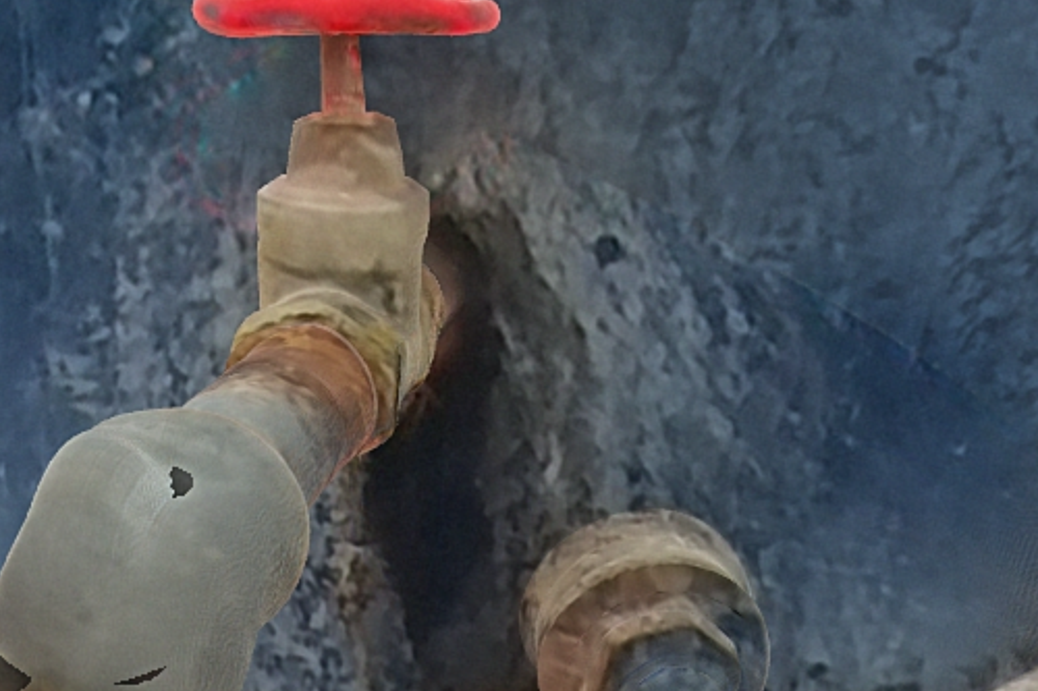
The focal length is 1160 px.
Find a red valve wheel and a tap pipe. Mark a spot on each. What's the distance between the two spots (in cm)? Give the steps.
Red valve wheel: pixel (304, 17), depth ≈ 19.8 cm
Tap pipe: pixel (331, 347), depth ≈ 20.8 cm
Difference across the image ≈ 5.6 cm
Depth difference = 20.8 - 19.8 = 1.0 cm
Distance = √(difference across the image² + depth difference²) = √(5.6² + 1.0²) = 5.7 cm
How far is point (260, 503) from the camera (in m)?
0.15
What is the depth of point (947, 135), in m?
0.31
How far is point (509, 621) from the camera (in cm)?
32.4
